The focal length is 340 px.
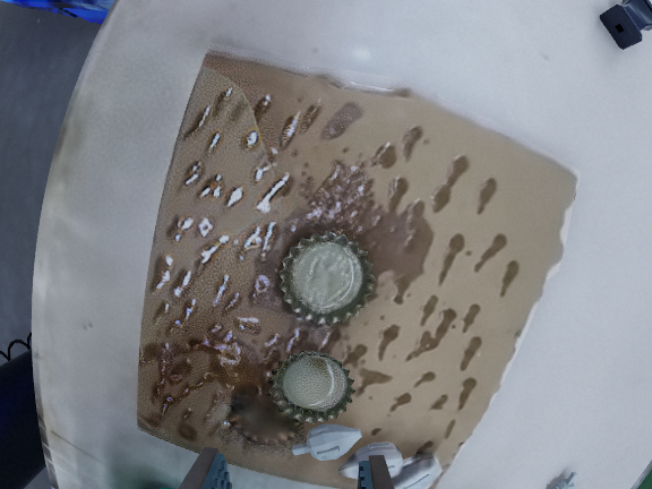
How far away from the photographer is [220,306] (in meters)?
0.12

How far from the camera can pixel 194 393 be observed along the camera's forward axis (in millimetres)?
124

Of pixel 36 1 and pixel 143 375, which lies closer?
pixel 143 375

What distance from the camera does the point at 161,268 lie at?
0.386ft

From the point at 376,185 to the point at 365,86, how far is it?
3.5cm

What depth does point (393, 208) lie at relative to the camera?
0.11 meters

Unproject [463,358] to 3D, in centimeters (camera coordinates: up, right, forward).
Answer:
(-4.4, 5.4, 11.9)

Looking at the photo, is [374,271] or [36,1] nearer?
[374,271]

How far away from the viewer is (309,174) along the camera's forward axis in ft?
0.37

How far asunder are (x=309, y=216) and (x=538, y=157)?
3.55 inches

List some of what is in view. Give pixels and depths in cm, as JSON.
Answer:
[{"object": "bottle cap", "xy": [337, 274], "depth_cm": 11.2}]

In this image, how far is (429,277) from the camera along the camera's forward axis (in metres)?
0.12

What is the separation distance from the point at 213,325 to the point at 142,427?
7.3 cm

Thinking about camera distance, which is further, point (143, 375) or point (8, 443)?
point (8, 443)

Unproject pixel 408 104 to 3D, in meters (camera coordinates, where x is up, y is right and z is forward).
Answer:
(0.049, 0.028, 0.108)

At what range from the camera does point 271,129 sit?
0.11 metres

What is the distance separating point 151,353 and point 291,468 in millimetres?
79

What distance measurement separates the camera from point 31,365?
0.33 metres
